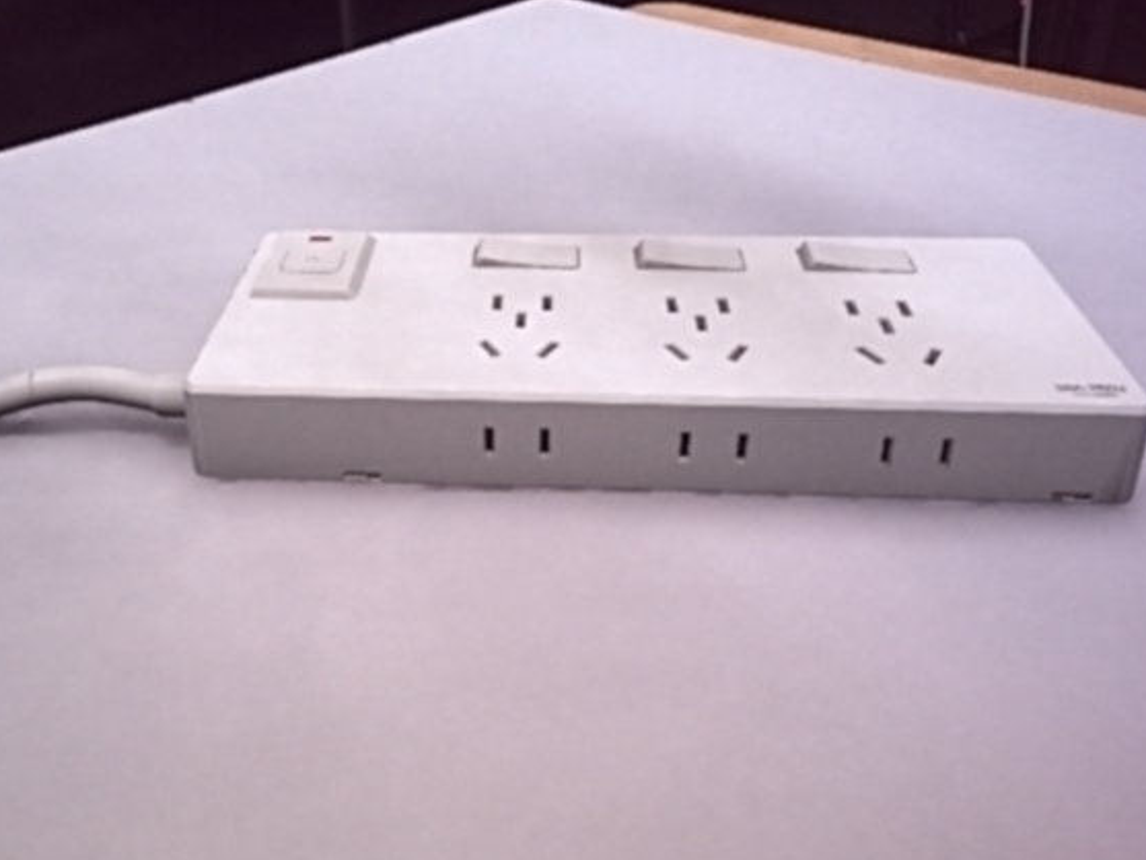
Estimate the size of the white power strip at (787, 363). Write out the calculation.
Real span ≈ 21.4 cm
Edge pixels: (204, 346), (1129, 373)
Apparent span = √((1129 − 204)² + (373 − 346)²) = 925 px
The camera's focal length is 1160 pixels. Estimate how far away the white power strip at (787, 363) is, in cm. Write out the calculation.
Distance from the camera = focal length × real span ÷ apparent span = 1160 × 21.4 ÷ 925 = 26.8 cm
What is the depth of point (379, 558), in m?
0.25
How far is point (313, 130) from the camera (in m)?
0.49
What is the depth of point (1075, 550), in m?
0.25
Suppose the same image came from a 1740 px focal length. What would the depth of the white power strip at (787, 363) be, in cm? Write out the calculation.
Distance from the camera = focal length × real span ÷ apparent span = 1740 × 21.4 ÷ 925 = 40.3 cm
